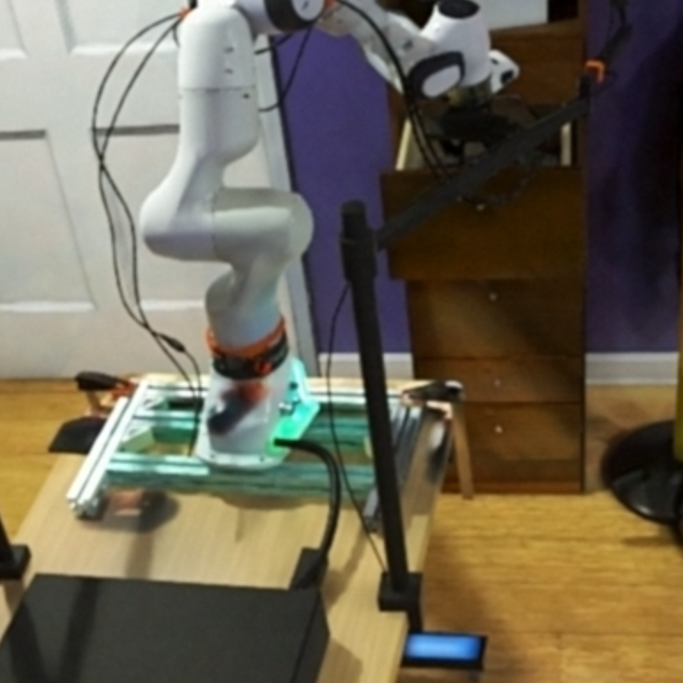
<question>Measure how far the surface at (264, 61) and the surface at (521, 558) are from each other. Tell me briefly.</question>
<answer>Looks like 1.21 m.</answer>
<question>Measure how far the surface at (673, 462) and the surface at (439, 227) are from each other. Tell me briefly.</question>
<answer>Looks like 0.95 m.</answer>
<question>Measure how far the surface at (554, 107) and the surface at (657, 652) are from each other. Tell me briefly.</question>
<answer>Looks like 1.09 m.</answer>
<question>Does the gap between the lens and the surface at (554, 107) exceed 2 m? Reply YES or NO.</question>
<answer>YES.</answer>
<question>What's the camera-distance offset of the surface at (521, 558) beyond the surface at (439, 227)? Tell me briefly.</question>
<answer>Roughly 0.50 m.</answer>
